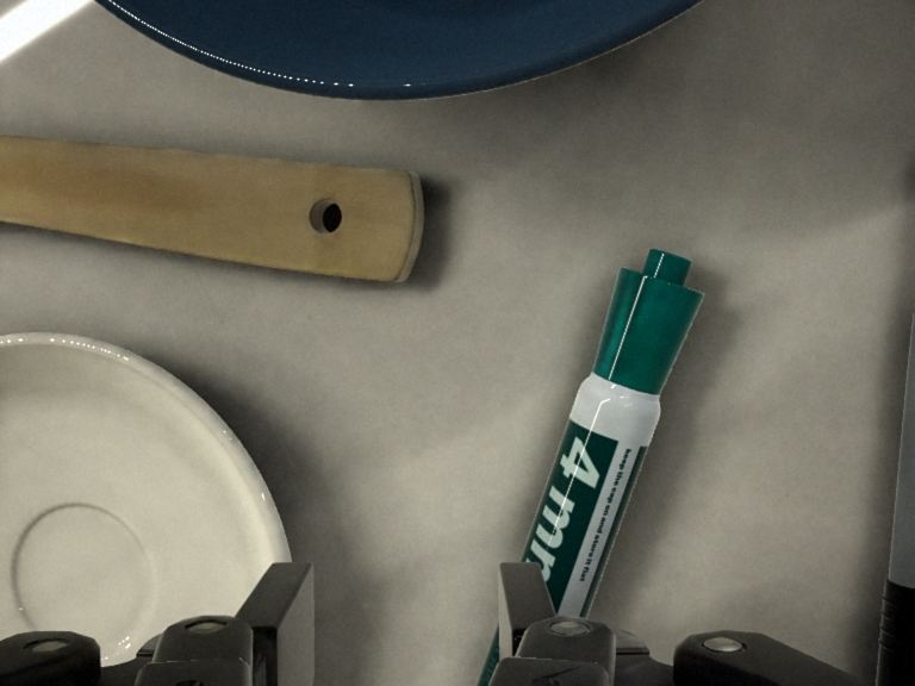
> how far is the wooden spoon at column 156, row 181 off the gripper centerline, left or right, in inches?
left: 2 in
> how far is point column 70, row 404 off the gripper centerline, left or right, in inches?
left: 3 in
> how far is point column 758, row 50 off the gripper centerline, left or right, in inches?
right: 3 in
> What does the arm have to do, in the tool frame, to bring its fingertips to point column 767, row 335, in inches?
right: 3 in, then up: 2 in, then forward: 2 in
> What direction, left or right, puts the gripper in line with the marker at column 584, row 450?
right
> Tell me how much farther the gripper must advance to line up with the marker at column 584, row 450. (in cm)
3 cm
